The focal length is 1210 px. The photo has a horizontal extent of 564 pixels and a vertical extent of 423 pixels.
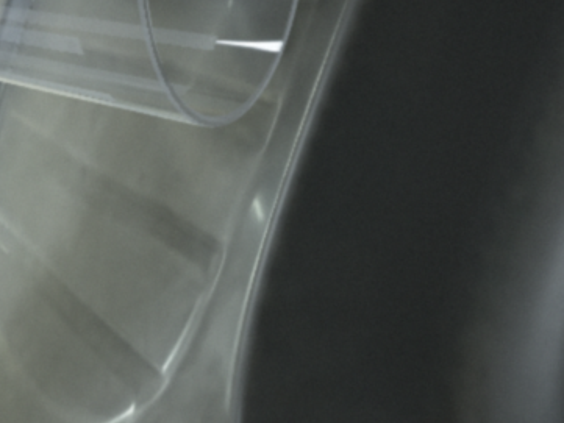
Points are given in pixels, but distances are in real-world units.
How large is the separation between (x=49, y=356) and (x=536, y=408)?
23.1 centimetres

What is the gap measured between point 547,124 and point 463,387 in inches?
3.77

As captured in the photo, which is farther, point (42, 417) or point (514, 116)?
point (42, 417)

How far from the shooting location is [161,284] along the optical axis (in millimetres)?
458

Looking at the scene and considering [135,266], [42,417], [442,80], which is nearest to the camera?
[442,80]

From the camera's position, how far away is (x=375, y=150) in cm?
40.6

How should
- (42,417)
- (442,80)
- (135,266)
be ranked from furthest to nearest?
(42,417) → (135,266) → (442,80)

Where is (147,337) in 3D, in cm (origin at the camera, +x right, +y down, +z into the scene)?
(-5.1, 4.8, 45.6)

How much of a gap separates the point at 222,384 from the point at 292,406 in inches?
0.95

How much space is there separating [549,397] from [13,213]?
1.103 ft

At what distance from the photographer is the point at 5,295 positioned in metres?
0.622

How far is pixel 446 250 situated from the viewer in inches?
16.71

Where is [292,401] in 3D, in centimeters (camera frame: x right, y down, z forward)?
(0.4, 6.2, 39.4)

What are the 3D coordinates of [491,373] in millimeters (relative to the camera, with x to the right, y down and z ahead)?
(73, 57, 426)

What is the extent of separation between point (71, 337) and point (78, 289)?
0.022m

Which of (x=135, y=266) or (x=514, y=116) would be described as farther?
(x=135, y=266)

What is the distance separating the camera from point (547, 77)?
1.397ft

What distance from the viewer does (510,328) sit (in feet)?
1.403

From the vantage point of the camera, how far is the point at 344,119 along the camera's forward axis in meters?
0.399

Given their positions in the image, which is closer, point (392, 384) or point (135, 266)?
point (392, 384)

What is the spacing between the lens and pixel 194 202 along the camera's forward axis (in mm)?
453

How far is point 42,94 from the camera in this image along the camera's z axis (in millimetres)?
657

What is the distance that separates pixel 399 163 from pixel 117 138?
0.173 metres
